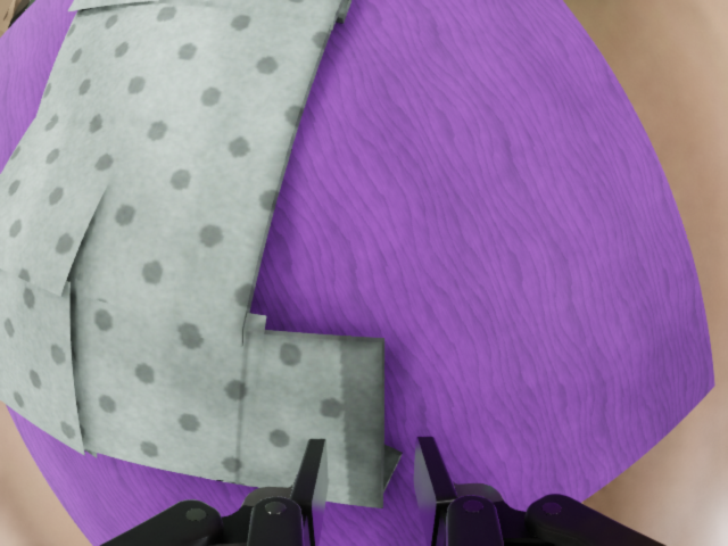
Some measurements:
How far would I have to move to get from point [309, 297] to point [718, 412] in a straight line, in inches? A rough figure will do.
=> 16 in
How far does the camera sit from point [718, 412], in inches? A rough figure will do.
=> Looks like 9 in.
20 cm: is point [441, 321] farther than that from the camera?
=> No
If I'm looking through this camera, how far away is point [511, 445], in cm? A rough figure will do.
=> I'd estimate 14 cm.
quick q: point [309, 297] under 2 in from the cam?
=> No
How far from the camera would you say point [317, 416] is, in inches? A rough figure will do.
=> Depth: 5 in.
